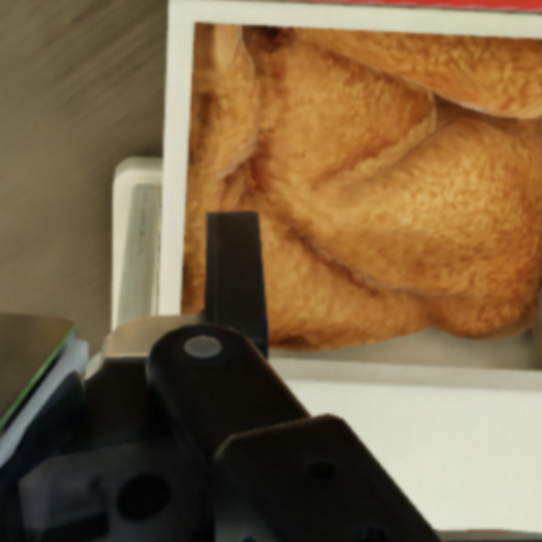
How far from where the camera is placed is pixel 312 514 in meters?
0.092

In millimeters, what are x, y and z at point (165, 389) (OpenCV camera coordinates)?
(-11, 12, 117)

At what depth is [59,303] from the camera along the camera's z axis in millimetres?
410

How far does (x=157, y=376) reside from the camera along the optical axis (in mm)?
120

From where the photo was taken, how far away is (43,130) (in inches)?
14.45

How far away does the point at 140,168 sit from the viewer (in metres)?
0.367

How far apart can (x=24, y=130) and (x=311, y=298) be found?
12.0 cm

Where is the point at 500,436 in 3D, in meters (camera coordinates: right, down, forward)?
(0.059, 0.042, 0.301)

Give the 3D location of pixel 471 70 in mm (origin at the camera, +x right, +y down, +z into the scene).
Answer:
(49, -49, 280)

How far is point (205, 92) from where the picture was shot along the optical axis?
272 mm

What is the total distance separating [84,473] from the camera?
4.62 inches

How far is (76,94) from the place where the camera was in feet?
1.179

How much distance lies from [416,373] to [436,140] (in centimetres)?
6.0

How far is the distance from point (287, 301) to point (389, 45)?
0.240 feet

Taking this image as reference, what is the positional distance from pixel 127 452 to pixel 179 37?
0.469 feet

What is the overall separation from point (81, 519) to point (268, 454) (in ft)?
0.099

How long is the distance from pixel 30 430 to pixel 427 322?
0.231m

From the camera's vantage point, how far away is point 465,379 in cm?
29.4
